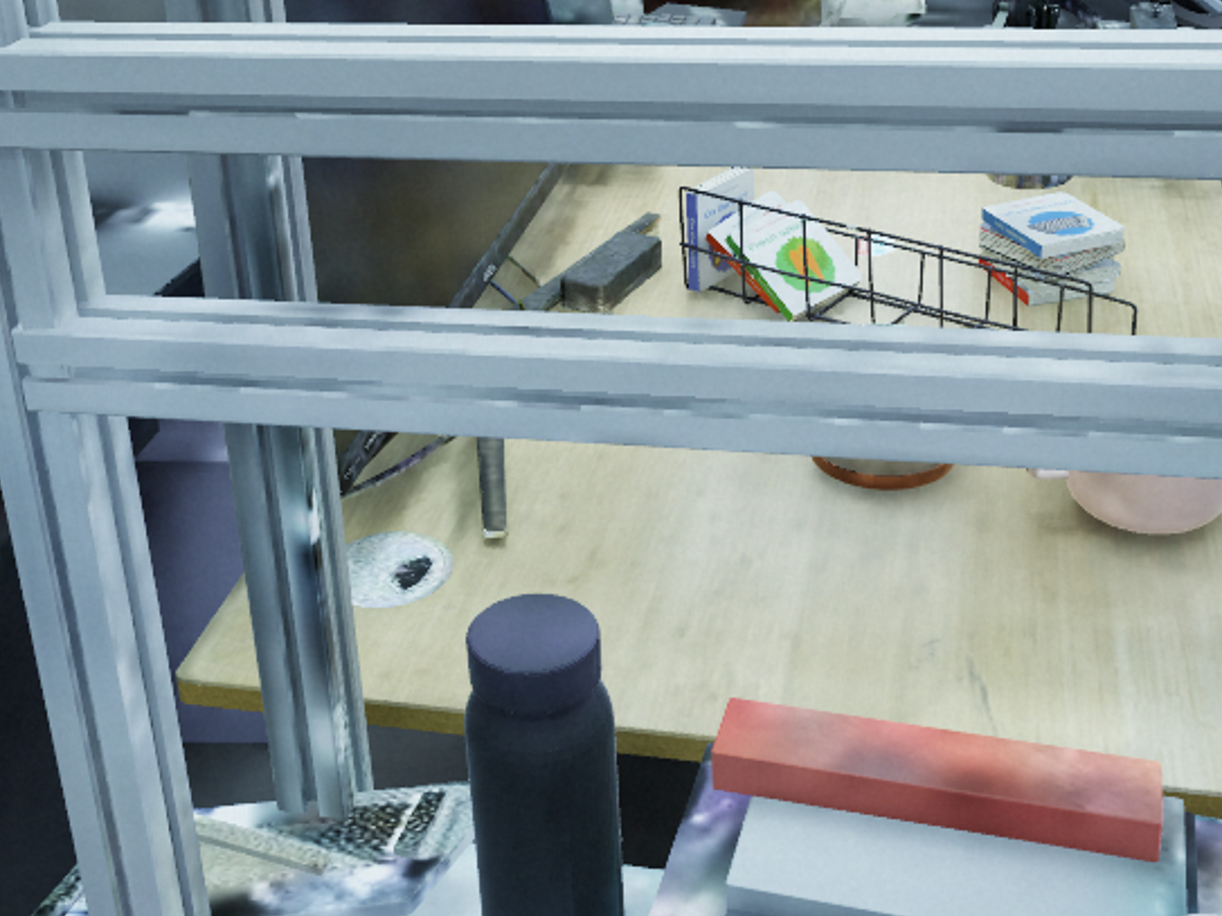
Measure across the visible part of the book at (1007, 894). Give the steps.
Actual size ≈ 21.0 cm
Edges: (727, 894), (1185, 894)
Size in pixels = 1185 - 727 = 458 px
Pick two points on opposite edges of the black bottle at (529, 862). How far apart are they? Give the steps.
Actual size ≈ 7.6 cm
Edges: (477, 867), (620, 854)
Size in pixels = √((620 - 477)² + (867 - 854)²) = 144 px
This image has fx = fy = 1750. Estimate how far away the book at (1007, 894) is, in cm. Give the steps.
Distance = focal length × actual size / size in pixels = 1750 × 21.0 / 458 = 80.2 cm
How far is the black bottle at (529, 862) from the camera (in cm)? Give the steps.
Distance = focal length × actual size / size in pixels = 1750 × 7.6 / 144 = 92.4 cm
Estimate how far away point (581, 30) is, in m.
0.606
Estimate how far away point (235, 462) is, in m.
0.940
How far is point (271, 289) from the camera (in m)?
0.892
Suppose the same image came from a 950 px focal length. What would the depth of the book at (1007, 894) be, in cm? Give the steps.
Distance = focal length × actual size / size in pixels = 950 × 21.0 / 458 = 43.6 cm
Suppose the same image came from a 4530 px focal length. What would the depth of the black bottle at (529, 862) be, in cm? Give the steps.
Distance = focal length × actual size / size in pixels = 4530 × 7.6 / 144 = 239.1 cm
